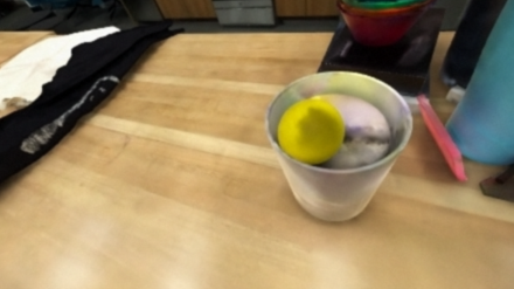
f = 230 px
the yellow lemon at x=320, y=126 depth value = 5 in
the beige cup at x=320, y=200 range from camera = 7 in
